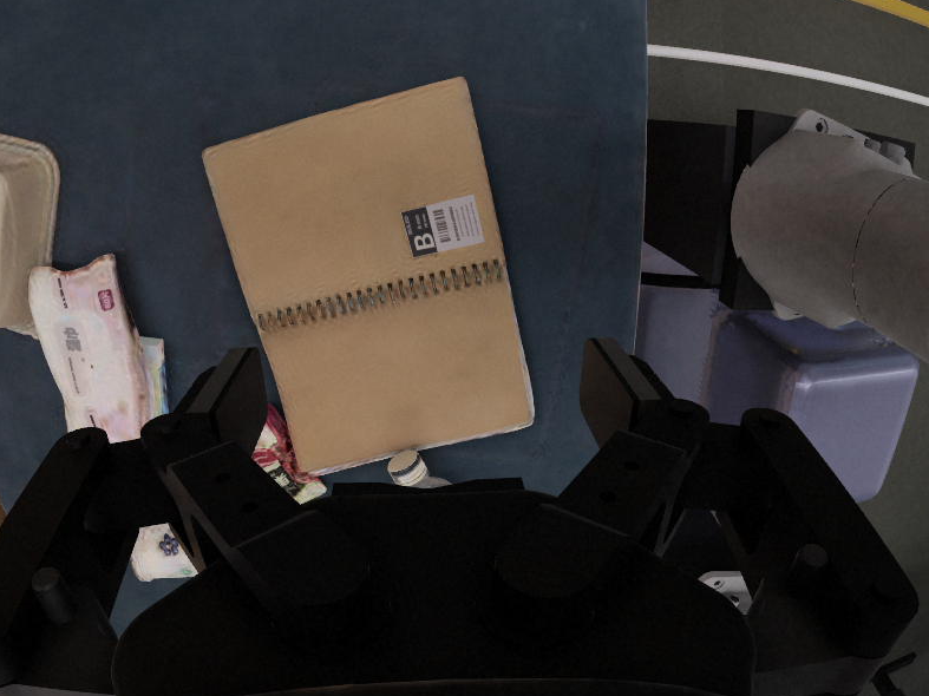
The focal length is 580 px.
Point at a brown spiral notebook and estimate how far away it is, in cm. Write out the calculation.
Pixel: (354, 195)
Edges: (250, 314), (502, 249)
Size in pixels = √((502 − 250)² + (314 − 249)²) = 260 px
Actual size ≈ 21.1 cm
Distance = focal length × actual size / size in pixels = 580 × 21.1 / 260 = 47.1 cm
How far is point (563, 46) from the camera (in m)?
0.390
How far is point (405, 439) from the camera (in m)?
0.505
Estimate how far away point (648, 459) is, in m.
0.084
